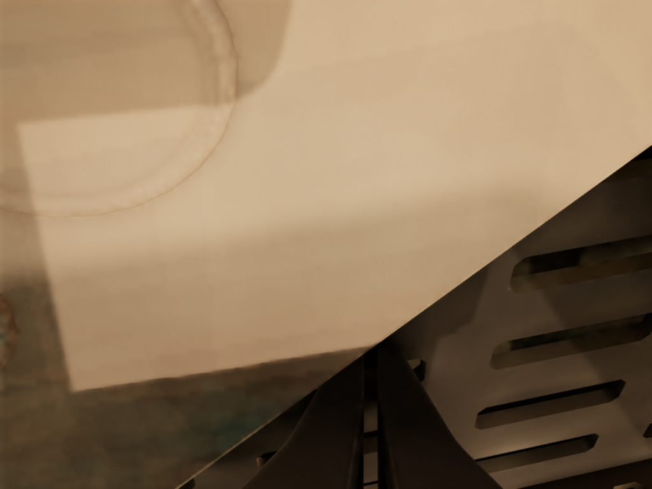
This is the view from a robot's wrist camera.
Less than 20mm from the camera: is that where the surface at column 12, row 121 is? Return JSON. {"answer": false}
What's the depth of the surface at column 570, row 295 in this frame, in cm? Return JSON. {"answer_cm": 10.9}
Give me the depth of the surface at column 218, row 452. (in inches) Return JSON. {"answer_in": 3.2}
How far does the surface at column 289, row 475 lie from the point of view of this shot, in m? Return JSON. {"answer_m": 0.071}
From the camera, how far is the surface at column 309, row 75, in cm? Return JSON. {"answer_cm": 4.7}
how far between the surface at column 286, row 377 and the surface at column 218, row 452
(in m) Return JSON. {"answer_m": 0.016}
